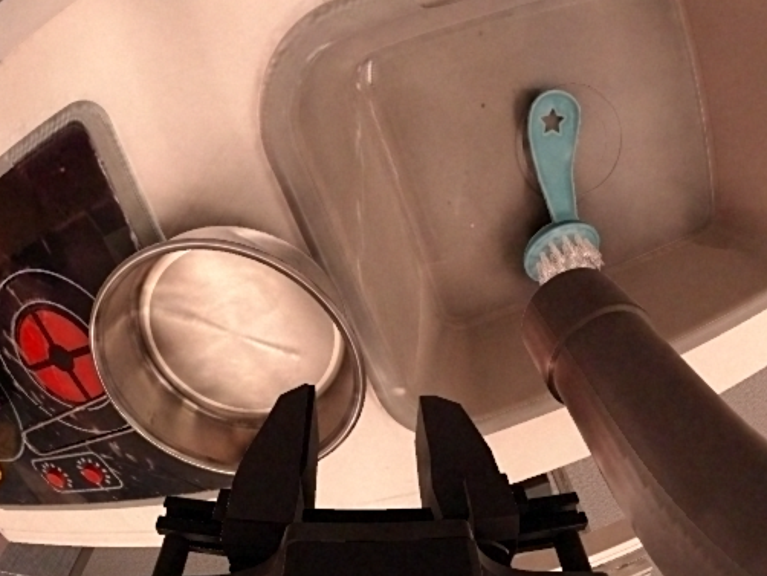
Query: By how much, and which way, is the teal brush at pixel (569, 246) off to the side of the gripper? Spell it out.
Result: nine centimetres right
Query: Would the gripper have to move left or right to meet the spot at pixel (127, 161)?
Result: left
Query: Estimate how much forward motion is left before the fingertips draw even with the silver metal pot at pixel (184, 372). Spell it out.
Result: four centimetres
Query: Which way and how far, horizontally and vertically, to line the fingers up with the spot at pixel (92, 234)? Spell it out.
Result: eleven centimetres left and four centimetres up
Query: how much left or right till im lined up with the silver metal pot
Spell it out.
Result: eight centimetres left
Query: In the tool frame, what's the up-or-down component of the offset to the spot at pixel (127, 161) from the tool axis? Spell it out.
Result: seven centimetres up
